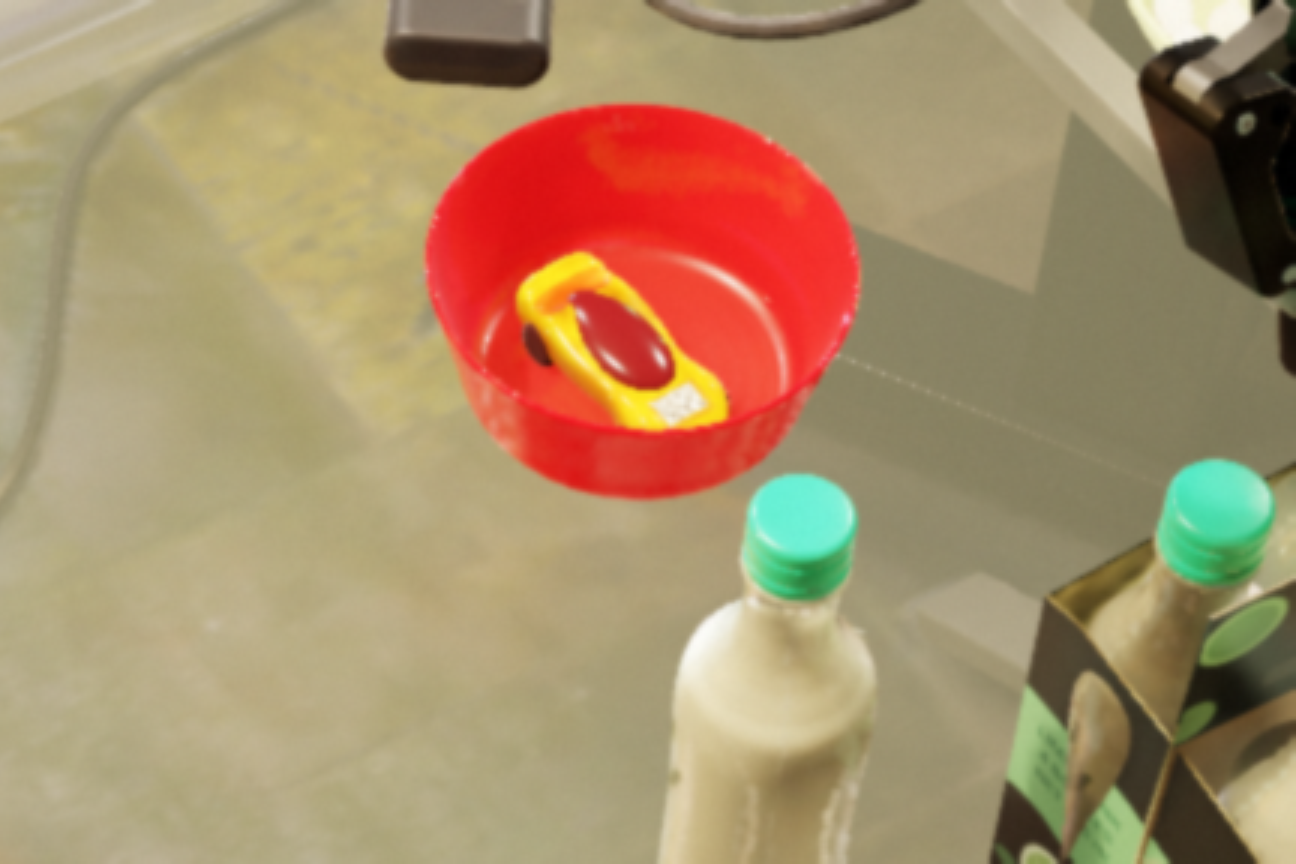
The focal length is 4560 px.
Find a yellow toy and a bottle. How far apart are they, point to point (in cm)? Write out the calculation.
Yellow toy: at (592, 328), depth ~ 126.3 cm
Bottle: at (799, 712), depth ~ 107.6 cm
Difference in the image plane ~ 10.5 cm
Depth difference = 126.3 - 107.6 = 18.7 cm
Total distance = sqrt(difference in the image plane**2 + depth difference**2) = sqrt(10.5**2 + 18.7**2) = 21.4 cm
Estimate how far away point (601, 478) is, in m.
1.24
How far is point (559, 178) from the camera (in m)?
1.29
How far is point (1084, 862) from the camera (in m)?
1.14
